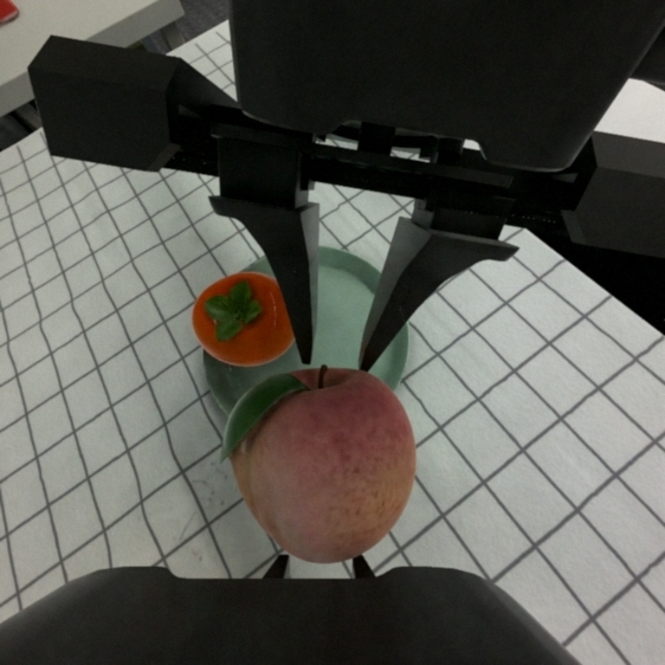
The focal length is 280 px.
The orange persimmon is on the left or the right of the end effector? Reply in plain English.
The answer is left.
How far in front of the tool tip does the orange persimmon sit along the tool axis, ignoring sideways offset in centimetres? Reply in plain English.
That'd be 11.3 centimetres.
